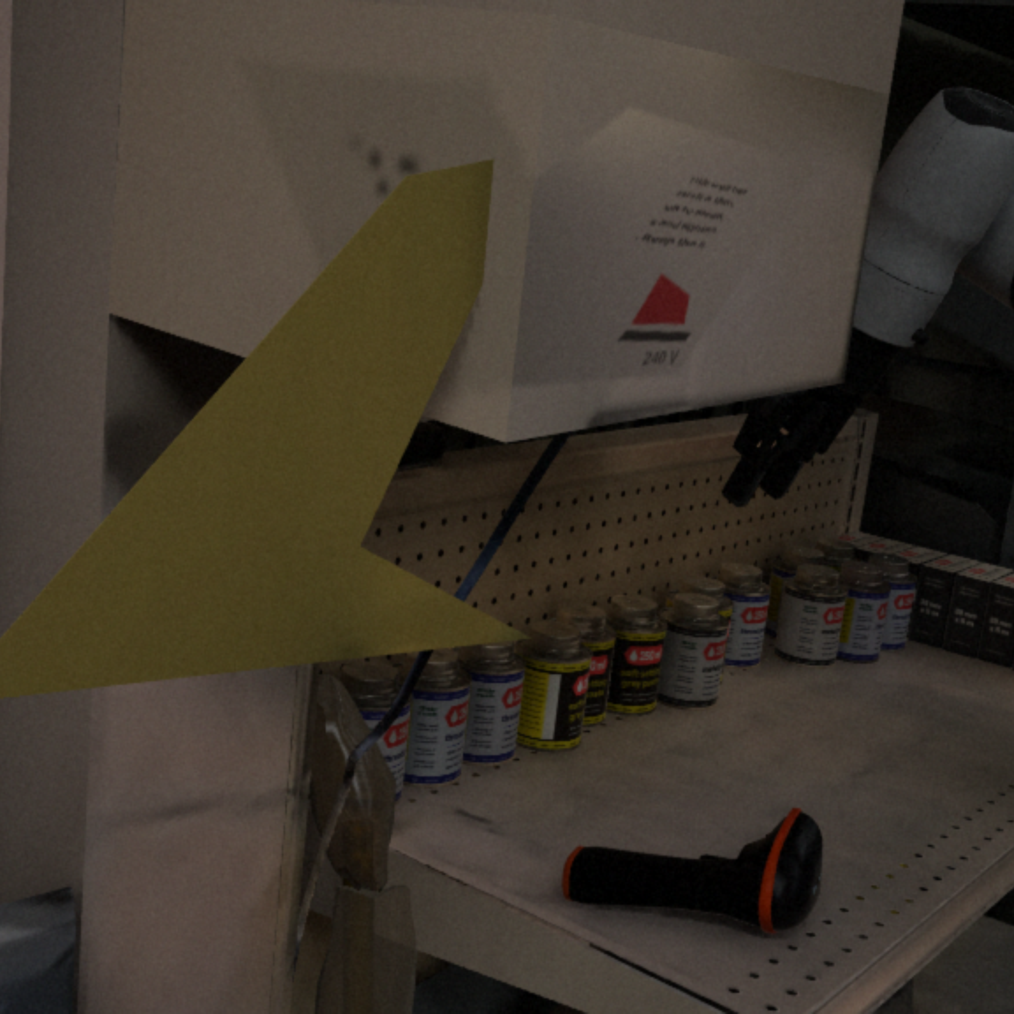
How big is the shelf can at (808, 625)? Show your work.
Real size ≈ 10.7 cm
Endpoints: (802, 667), (819, 565)
Apparent size = √((819 − 802)² + (667 − 565)²) = 103 px
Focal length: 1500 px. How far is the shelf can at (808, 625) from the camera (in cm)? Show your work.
Distance = focal length × real size ÷ apparent size = 1500 × 10.7 ÷ 103 = 155.8 cm
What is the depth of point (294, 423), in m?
0.54
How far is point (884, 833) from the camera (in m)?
1.16
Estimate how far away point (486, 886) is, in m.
1.00
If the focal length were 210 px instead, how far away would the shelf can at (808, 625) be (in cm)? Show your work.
Distance = focal length × real size ÷ apparent size = 210 × 10.7 ÷ 103 = 21.8 cm
